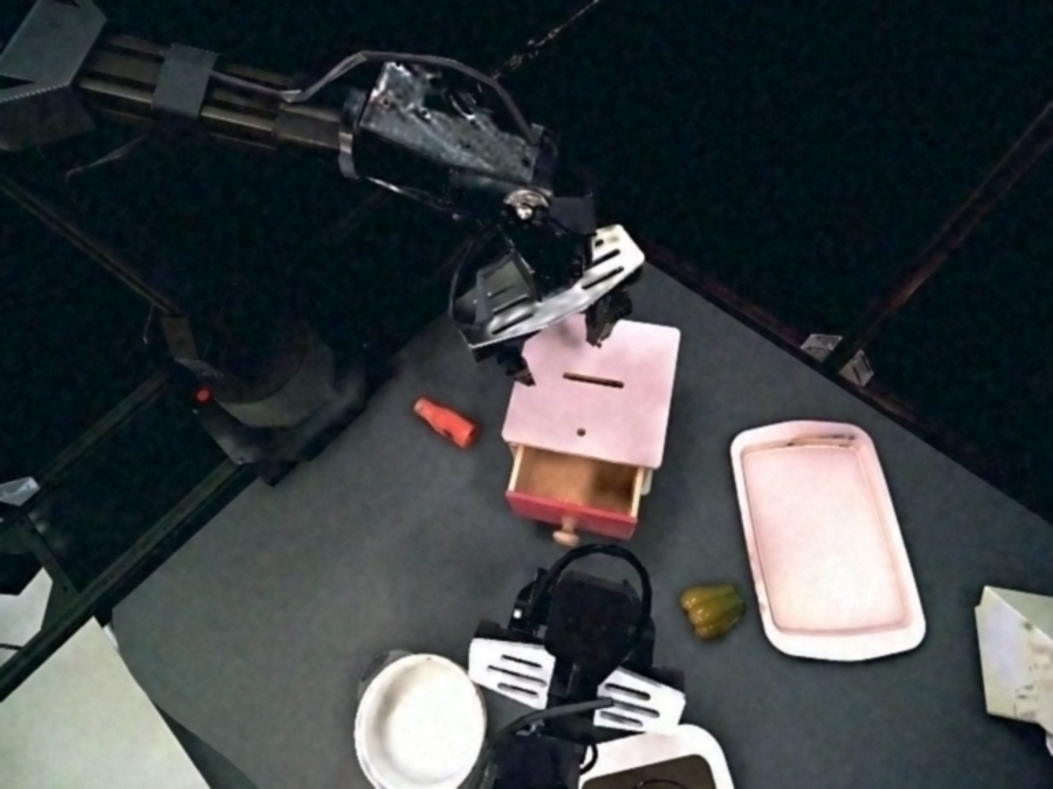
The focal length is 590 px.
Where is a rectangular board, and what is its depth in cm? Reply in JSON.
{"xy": [828, 569], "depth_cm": 57.9}
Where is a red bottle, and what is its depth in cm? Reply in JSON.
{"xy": [438, 414], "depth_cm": 65.6}
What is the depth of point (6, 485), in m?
0.662
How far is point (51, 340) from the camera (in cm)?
62.2
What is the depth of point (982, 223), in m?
0.436
